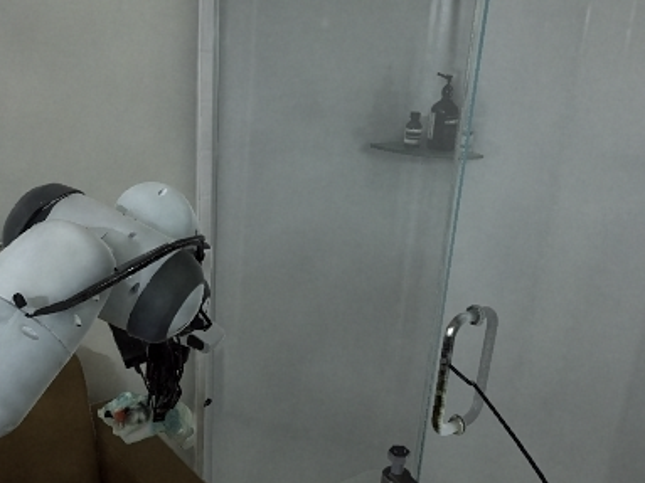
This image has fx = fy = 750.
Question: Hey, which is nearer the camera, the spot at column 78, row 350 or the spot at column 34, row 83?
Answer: spot at column 34, row 83

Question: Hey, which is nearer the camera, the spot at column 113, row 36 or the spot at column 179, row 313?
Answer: spot at column 179, row 313

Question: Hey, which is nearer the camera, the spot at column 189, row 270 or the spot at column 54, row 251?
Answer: spot at column 54, row 251

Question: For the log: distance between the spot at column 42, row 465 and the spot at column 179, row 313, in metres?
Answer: 0.92

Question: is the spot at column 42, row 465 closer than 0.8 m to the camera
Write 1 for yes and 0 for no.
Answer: 0

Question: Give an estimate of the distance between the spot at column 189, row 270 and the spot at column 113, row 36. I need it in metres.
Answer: 0.95

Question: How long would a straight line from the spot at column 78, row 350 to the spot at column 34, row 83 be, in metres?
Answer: 0.60

